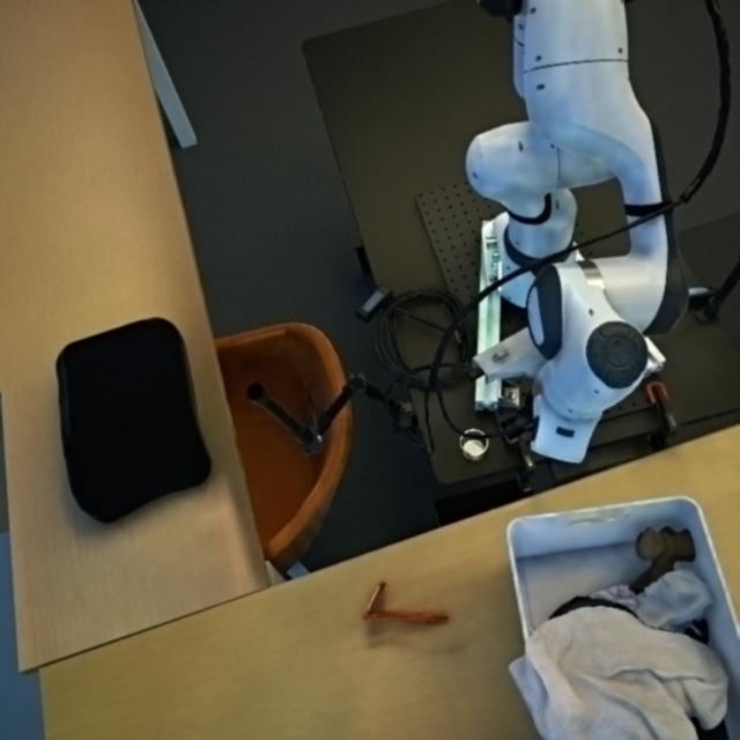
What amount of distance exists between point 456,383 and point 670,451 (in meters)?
0.40

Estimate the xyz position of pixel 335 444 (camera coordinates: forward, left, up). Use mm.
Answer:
(1407, 62, -135)

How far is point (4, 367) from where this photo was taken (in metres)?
1.62

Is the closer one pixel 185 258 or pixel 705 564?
pixel 705 564

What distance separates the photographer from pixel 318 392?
1674mm

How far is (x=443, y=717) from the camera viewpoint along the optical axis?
1.21m

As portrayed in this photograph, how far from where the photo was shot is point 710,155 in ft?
2.84

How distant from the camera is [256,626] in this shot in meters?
1.31

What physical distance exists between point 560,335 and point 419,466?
1.38 metres

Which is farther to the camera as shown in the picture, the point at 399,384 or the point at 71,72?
the point at 399,384

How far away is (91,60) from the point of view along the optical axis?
81.18 inches

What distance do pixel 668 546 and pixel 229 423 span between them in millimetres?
810

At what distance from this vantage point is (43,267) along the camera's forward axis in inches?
68.54

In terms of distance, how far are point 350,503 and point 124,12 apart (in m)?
1.50

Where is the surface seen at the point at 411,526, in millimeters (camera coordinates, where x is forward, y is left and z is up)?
(2127, -113, -430)

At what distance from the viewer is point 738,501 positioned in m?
1.31

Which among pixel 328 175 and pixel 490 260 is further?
pixel 328 175
